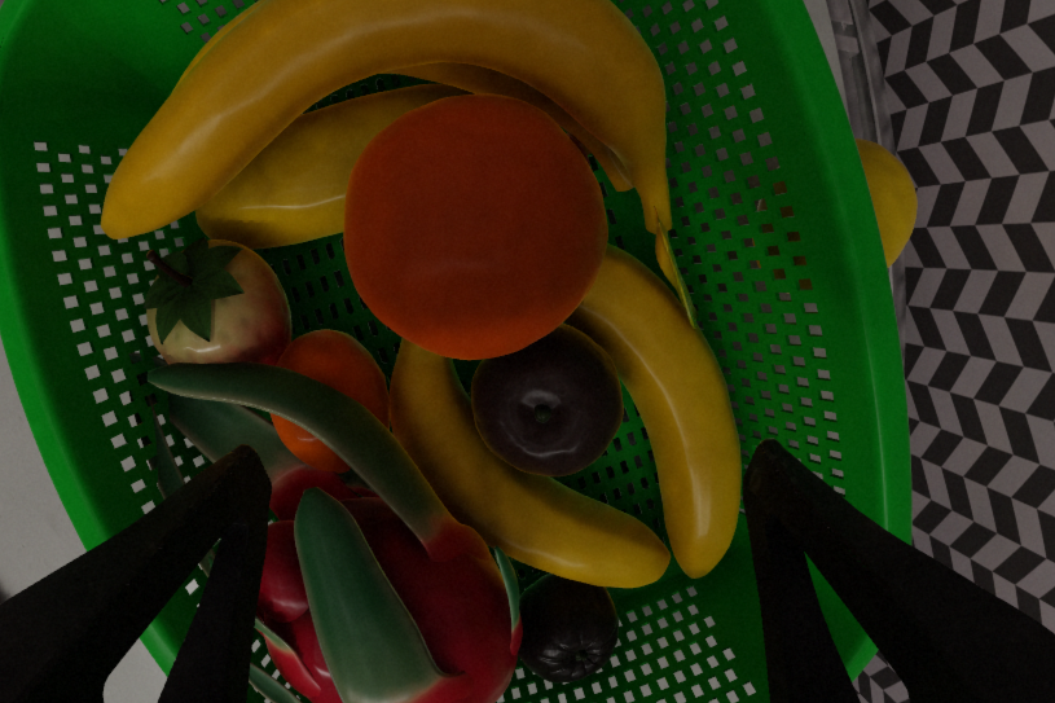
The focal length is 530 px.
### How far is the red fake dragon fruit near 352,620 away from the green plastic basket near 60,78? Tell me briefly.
203 mm or so.

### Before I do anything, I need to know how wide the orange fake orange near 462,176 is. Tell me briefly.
66 mm or so.

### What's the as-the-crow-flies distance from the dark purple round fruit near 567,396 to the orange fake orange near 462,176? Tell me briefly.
Close to 81 mm.

